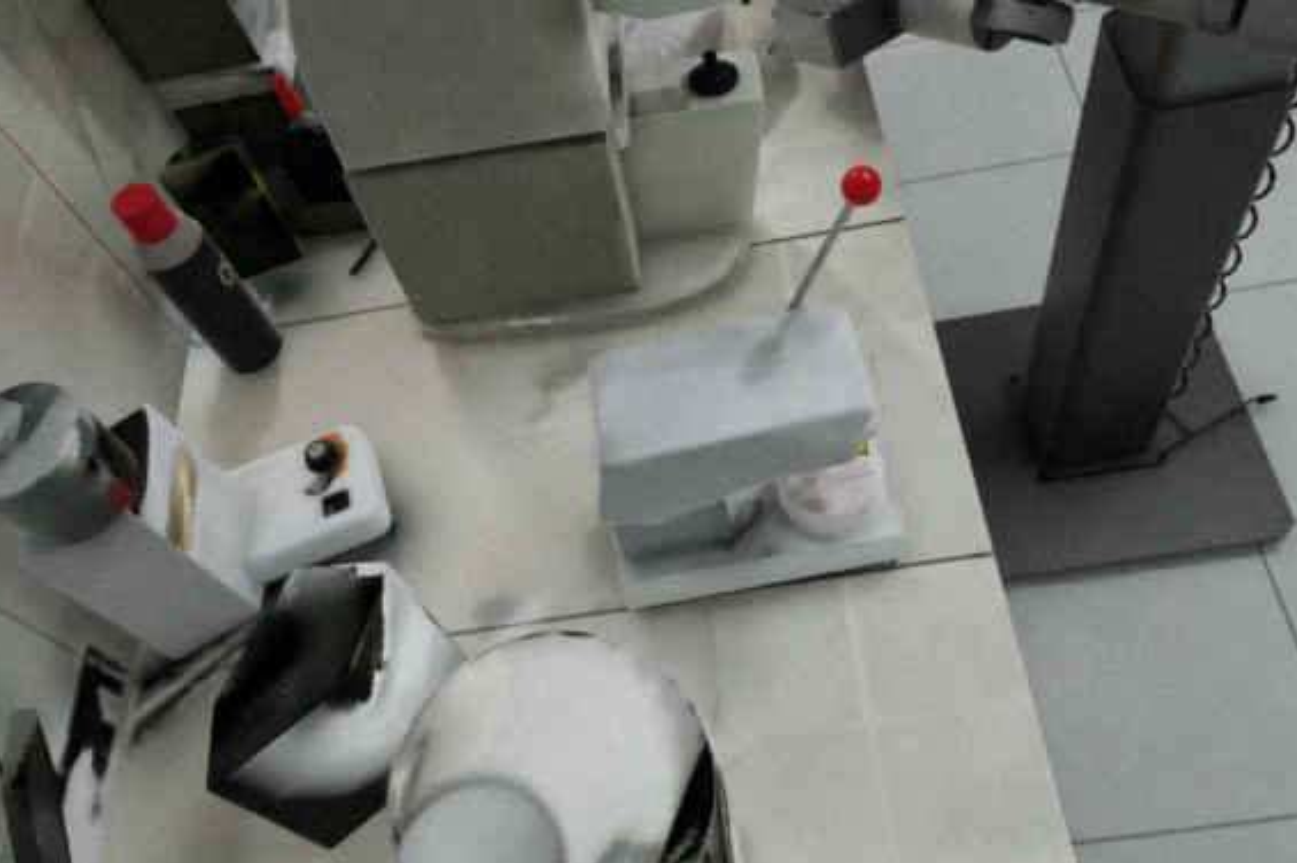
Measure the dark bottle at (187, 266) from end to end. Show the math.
Physical size ~ 17.7 cm
Opposite edges: (121, 189), (270, 363)
Apparent size = sqrt((270 - 121)**2 + (363 - 189)**2) = 229 px
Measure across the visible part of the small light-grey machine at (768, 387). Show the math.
Physical size ~ 15.2 cm
Opposite edges: (587, 400), (867, 380)
Apparent size = sqrt((867 - 587)**2 + (400 - 380)**2) = 281 px
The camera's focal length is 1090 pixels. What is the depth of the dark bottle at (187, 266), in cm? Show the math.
Distance from the camera = focal length * physical size / apparent size = 1090 * 17.7 / 229 = 84.2 cm
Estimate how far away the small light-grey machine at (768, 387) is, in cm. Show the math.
Distance from the camera = focal length * physical size / apparent size = 1090 * 15.2 / 281 = 59.0 cm
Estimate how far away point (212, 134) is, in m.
0.960
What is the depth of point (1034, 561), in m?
1.618
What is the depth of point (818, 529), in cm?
70.0
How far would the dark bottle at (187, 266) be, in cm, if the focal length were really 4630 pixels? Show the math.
Distance from the camera = focal length * physical size / apparent size = 4630 * 17.7 / 229 = 357.9 cm
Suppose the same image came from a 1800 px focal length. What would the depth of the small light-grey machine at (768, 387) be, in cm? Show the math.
Distance from the camera = focal length * physical size / apparent size = 1800 * 15.2 / 281 = 97.4 cm
